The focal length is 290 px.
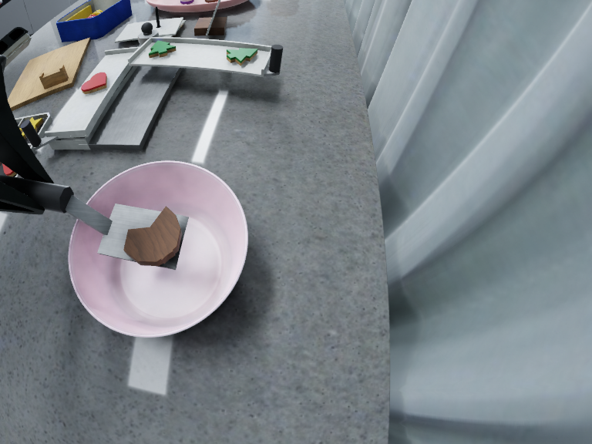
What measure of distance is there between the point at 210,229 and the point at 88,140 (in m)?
0.173

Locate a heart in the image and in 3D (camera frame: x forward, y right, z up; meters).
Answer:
[97, 85], at (0.255, -0.226, 0.156)

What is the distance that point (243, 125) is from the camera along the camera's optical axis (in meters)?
0.292

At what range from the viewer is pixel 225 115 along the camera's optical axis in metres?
0.296

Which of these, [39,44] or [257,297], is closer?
[257,297]

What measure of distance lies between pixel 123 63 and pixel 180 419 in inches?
15.34

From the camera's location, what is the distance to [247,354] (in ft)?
0.613

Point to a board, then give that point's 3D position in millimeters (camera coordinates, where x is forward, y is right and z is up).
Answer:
(55, 78), at (277, -336, 201)

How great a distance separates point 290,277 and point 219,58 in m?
0.250

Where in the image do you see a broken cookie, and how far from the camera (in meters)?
(167,243), 0.147 meters

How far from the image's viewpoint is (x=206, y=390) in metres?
0.170

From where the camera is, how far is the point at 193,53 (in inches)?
11.42

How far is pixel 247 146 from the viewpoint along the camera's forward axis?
0.912 feet

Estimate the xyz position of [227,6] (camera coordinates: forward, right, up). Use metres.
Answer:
(0.428, -0.126, 0.395)

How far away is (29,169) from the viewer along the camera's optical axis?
0.114 m

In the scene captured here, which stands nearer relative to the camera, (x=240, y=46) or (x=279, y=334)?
(x=279, y=334)

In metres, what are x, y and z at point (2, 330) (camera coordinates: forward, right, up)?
(0.149, -0.252, -0.093)

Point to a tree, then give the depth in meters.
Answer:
[241,58], 0.279 meters

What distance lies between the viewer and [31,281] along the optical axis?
177 millimetres

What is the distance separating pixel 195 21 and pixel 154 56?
8.20 inches

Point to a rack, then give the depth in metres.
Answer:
[129, 75], 0.297 metres

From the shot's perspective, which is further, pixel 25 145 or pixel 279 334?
pixel 279 334
